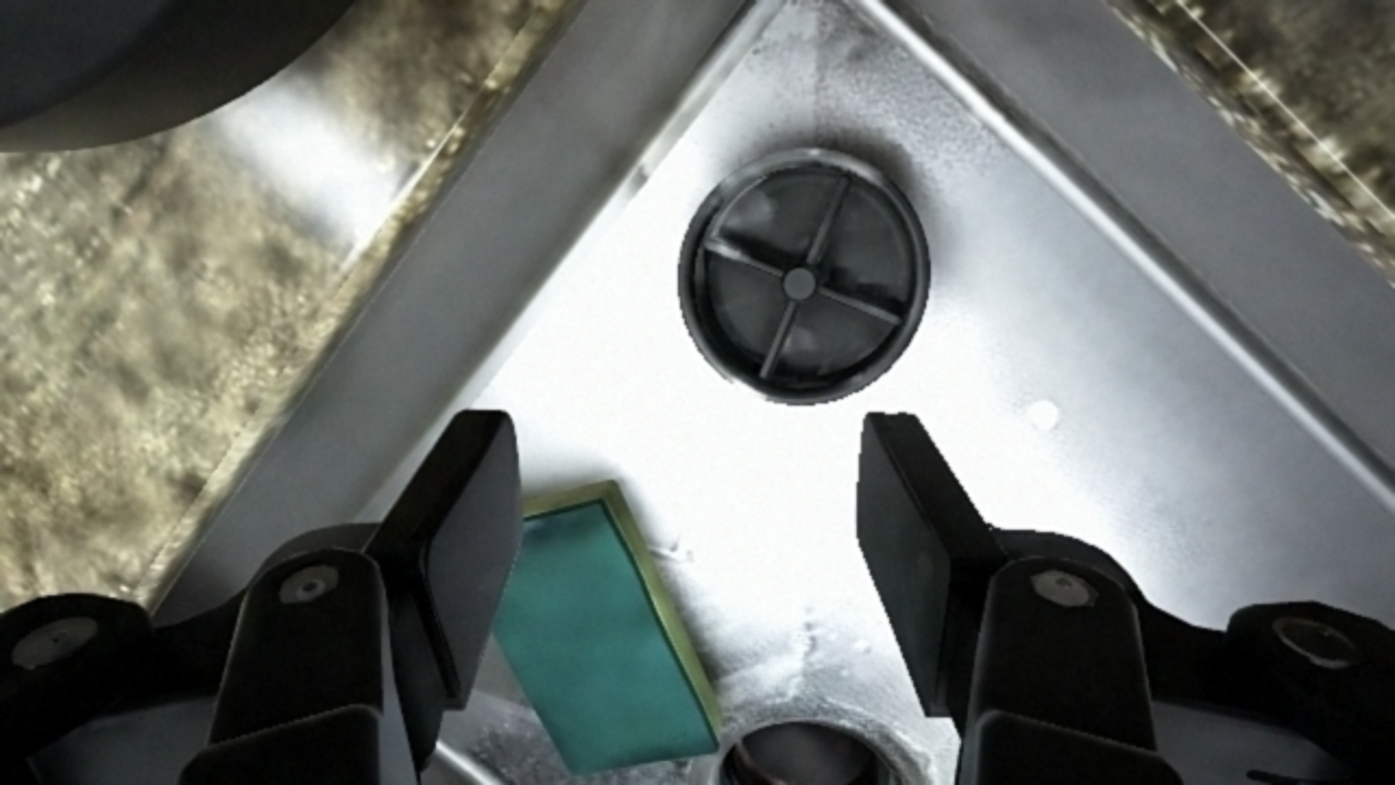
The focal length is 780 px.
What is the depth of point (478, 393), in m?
0.331
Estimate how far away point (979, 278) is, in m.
0.285
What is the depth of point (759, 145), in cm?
28.2
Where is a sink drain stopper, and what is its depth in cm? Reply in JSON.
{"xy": [792, 254], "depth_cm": 28.2}
